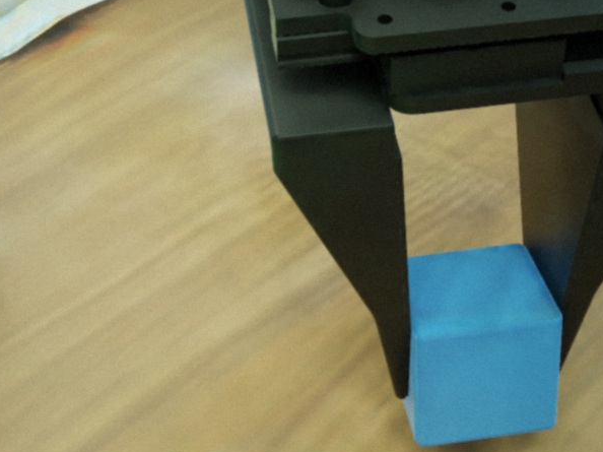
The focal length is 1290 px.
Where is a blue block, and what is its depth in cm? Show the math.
Position in the image: (469, 384)
Endpoints: (468, 249), (492, 437)
Apparent span = √((492 − 468)² + (437 − 249)²) = 190 px
Actual span ≈ 4.0 cm
Depth = focal length × actual span ÷ apparent span = 1290 × 4.0 ÷ 190 = 27.2 cm
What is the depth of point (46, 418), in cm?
30.0
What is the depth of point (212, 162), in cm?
39.0
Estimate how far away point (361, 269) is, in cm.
23.8
